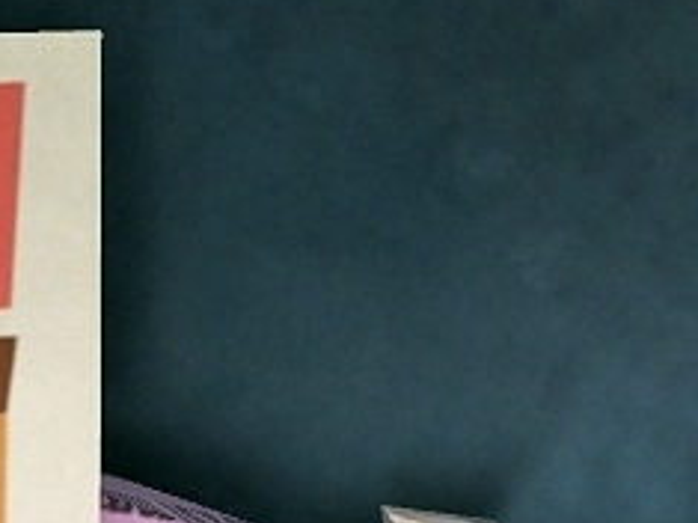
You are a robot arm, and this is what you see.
I'm checking: the spot at [610, 31] further than 6.7 inches from the camera? Answer yes or no. yes
What's the length of the vector from the spot at [396, 384] to the spot at [610, 31], in inches? Roughly is fine. 2
Estimate the distance from the camera to the spot at [60, 456]. Report lengths in inches. Roughly is fine. 9
